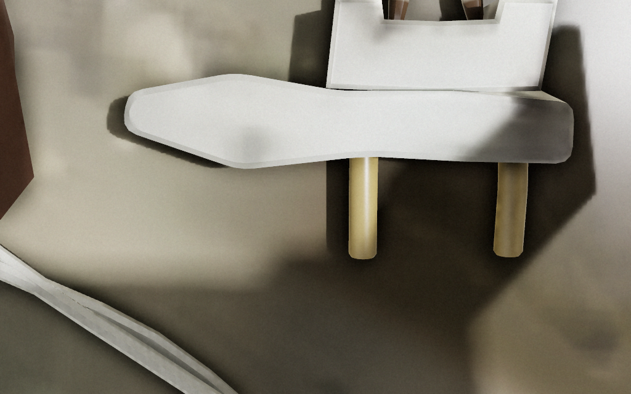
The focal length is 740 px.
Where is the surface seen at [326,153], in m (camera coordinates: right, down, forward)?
(0.001, -0.006, 0.095)

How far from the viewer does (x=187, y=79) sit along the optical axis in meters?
0.11

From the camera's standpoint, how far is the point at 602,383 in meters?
0.11

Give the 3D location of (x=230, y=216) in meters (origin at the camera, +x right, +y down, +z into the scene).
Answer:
(-0.013, 0.003, 0.110)

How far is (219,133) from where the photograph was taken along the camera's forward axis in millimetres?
95

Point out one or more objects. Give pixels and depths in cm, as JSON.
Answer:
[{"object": "white connector", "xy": [470, 106], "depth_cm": 9.4}, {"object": "white cable", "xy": [106, 319], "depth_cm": 10.9}]

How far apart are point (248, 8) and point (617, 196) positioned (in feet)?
0.20

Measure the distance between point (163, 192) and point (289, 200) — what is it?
0.062 ft

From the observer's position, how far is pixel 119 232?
11.1cm

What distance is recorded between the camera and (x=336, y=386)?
4.48 inches

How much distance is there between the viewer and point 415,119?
94 mm

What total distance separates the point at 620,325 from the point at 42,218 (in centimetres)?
8.8

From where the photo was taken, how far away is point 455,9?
105mm

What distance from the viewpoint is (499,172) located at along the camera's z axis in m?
0.10

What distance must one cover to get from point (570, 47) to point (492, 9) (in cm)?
1.7
